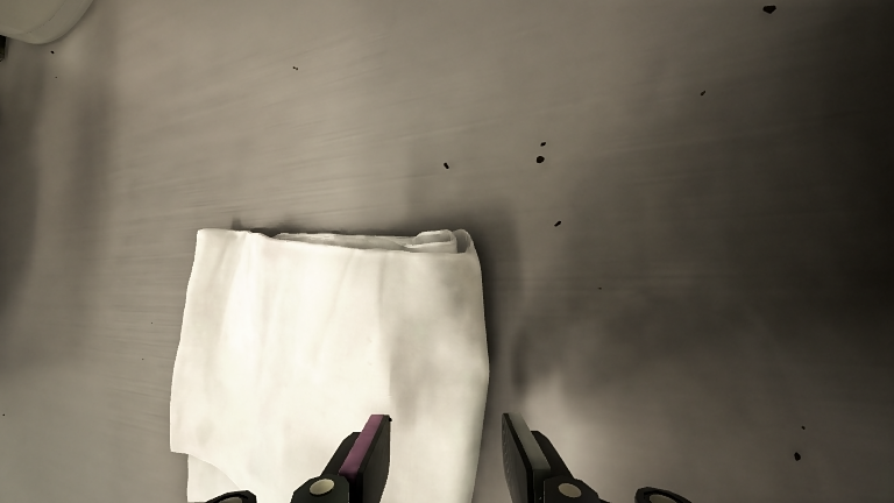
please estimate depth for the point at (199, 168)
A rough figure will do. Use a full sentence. The estimated depth of the point at (199, 168) from the camera is 22 centimeters.
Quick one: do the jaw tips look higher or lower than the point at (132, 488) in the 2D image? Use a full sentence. In the 2D image, the jaw tips appear higher than the point at (132, 488).
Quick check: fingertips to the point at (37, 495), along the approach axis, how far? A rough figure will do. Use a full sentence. Along where the gripper points, the separation between its tips and the point at (37, 495) is 16 centimeters.
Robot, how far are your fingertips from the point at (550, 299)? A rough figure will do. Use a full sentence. The point at (550, 299) sits 7 centimeters from the gripper's fingertips.
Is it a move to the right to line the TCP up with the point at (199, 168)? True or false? false
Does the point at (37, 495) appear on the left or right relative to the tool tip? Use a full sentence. The point at (37, 495) is positioned to the gripper's left.
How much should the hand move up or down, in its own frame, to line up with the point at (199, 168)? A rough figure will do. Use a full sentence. The up/down move of the end effector in its own frame that lines it up with the point at (199, 168) is 14 centimeters up.
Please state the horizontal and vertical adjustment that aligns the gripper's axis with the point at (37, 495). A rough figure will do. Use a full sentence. Aligning the claw with the point at (37, 495) in the end effector's frame takes 36 centimeters left and 13 centimeters down.
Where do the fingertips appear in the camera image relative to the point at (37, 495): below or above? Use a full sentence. The fingertips appear above the point at (37, 495) in the camera image.
